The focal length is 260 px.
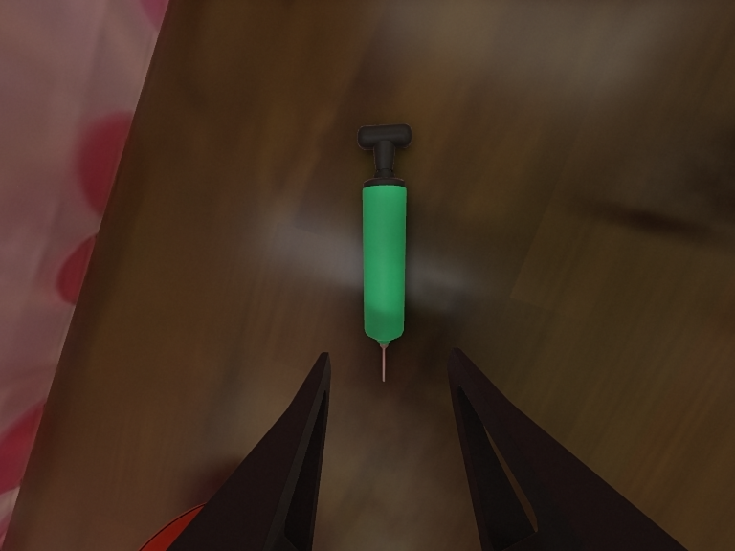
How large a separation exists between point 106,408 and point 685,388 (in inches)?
18.82

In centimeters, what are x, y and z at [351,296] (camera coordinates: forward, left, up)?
(20.7, 1.2, -1.6)

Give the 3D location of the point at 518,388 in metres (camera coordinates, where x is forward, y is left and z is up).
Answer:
(0.202, -0.115, -0.087)

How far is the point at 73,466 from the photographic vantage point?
0.262 m

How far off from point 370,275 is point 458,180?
92 millimetres

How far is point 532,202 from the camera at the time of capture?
0.184 meters

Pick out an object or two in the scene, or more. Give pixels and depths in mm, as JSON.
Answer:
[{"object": "green hand pump", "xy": [376, 275], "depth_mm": 173}]

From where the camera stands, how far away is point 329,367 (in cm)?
11.8

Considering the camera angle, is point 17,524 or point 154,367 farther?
point 17,524

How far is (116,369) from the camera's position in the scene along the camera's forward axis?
0.789ft

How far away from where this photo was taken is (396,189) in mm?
166

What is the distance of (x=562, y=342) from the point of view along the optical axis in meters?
0.194

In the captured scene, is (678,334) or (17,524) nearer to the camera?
(678,334)

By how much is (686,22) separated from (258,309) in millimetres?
342

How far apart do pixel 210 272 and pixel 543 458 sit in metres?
0.236

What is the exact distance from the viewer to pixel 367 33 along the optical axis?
0.181 metres

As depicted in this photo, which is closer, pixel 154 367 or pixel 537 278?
pixel 537 278

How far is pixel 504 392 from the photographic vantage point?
0.203 m
